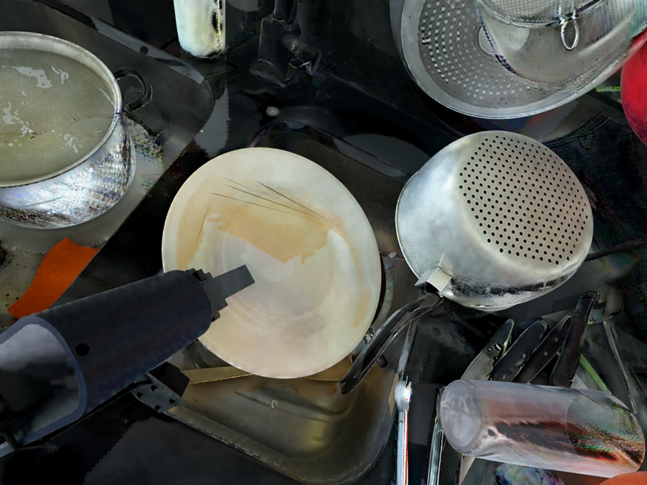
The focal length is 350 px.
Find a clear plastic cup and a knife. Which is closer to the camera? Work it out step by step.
Clear plastic cup: pixel (583, 441), depth ≈ 29.1 cm
Knife: pixel (488, 356), depth ≈ 37.3 cm
Depths: 29.1 < 37.3
Closer: clear plastic cup
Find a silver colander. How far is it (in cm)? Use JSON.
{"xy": [488, 251], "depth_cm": 32.8}
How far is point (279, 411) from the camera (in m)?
0.452
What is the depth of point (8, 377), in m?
0.159
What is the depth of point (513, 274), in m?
0.329
